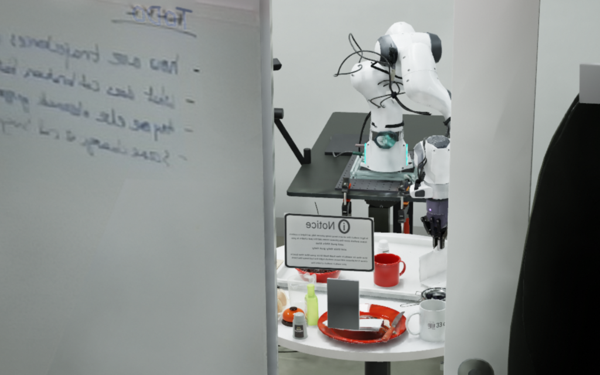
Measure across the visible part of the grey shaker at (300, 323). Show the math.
Real span ≈ 7.7 cm
Edges: (300, 312), (300, 339)
Span in the image = 339 - 312 = 27 px
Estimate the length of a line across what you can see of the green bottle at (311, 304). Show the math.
Real span ≈ 12.4 cm
Edges: (311, 283), (311, 325)
Span in the image = 325 - 283 = 42 px
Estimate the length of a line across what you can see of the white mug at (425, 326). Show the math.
Real span ≈ 11.8 cm
Edges: (425, 300), (425, 341)
Span in the image = 341 - 300 = 41 px
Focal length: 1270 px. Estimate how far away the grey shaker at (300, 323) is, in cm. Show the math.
Depth = focal length * real span / span in the image = 1270 * 7.7 / 27 = 362.2 cm
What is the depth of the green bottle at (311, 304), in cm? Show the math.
Depth = focal length * real span / span in the image = 1270 * 12.4 / 42 = 375.0 cm
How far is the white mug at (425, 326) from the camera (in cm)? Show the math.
Depth = focal length * real span / span in the image = 1270 * 11.8 / 41 = 365.5 cm
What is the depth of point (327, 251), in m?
2.691
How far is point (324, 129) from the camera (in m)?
5.125
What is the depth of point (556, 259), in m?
2.596
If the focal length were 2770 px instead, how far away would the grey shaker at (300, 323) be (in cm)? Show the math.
Depth = focal length * real span / span in the image = 2770 * 7.7 / 27 = 790.0 cm
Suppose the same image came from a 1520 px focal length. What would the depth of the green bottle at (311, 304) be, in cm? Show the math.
Depth = focal length * real span / span in the image = 1520 * 12.4 / 42 = 448.8 cm
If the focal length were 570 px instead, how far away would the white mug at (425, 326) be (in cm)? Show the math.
Depth = focal length * real span / span in the image = 570 * 11.8 / 41 = 164.0 cm
